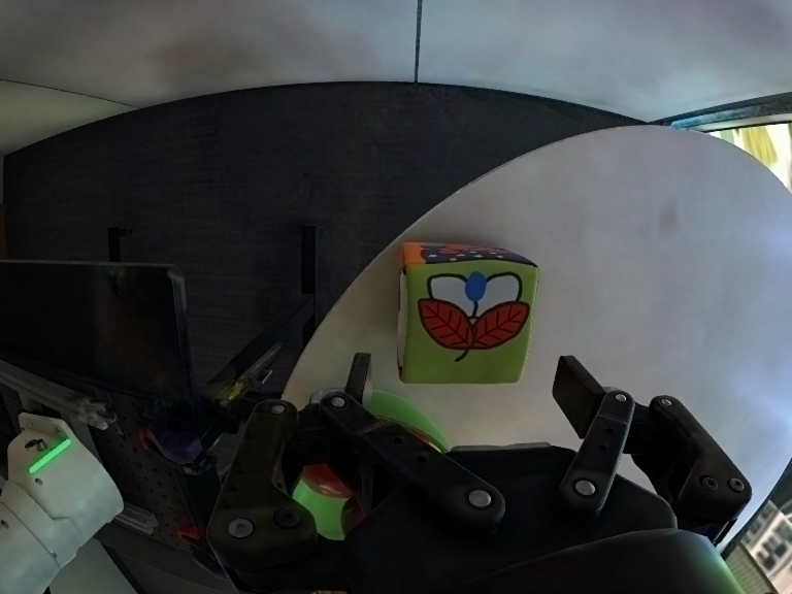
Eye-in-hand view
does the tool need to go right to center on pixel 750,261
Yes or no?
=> yes
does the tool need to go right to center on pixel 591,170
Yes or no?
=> yes
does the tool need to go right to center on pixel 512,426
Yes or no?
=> yes
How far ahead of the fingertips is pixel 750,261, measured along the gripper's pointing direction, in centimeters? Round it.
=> 12
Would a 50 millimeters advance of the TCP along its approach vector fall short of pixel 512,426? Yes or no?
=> yes
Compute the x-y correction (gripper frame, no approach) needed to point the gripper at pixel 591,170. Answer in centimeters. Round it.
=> 12 to the right and 11 up
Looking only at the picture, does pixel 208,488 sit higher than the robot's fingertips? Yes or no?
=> no
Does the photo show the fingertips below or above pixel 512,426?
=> above
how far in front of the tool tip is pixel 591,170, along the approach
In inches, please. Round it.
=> 5
